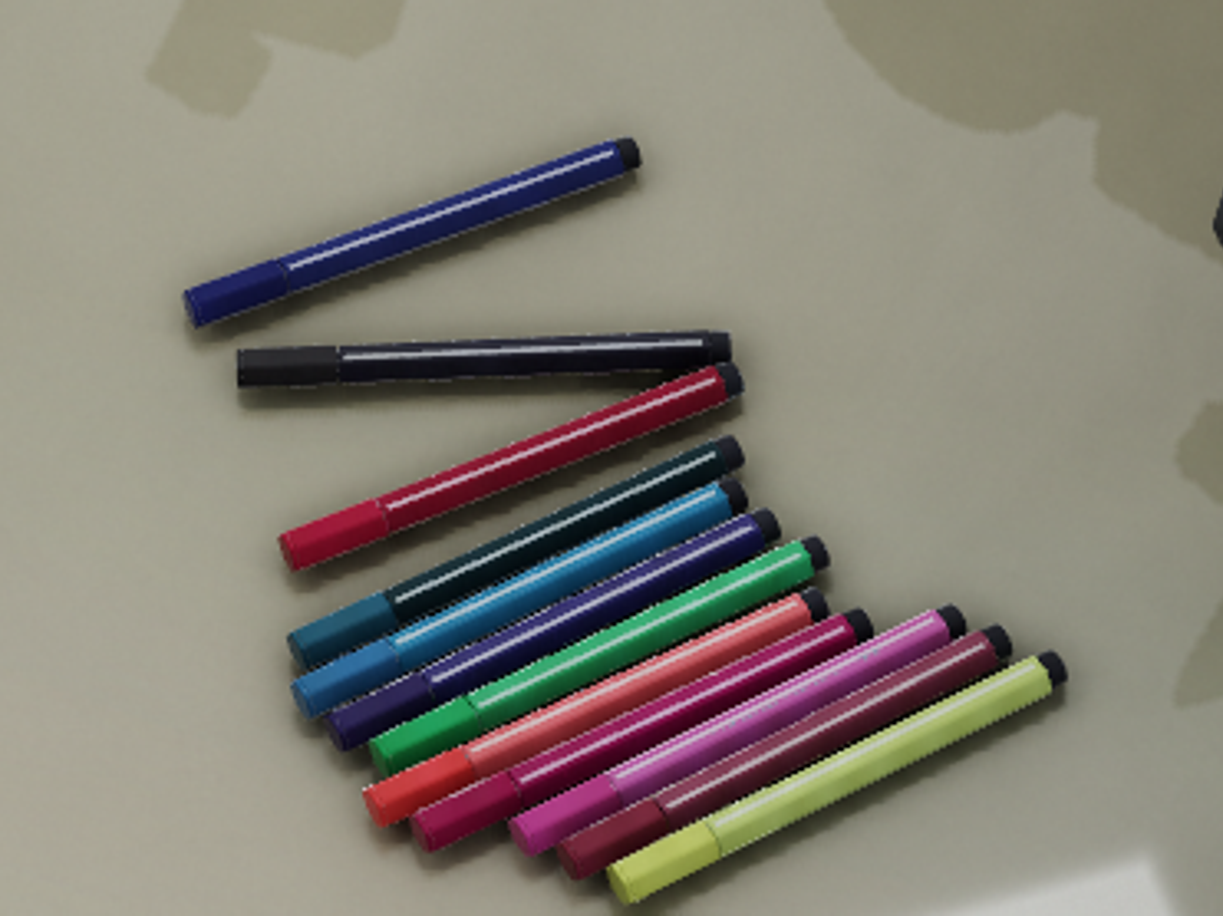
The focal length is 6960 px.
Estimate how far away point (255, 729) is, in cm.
175.1
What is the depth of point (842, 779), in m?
1.72
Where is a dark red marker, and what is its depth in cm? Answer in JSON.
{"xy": [796, 746], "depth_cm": 172.6}
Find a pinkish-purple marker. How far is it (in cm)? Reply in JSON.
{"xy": [927, 627], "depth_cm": 174.6}
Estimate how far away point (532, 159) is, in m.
1.86
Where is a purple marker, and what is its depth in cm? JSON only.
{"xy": [677, 565], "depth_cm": 176.3}
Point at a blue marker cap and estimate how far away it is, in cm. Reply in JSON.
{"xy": [222, 304], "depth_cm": 182.4}
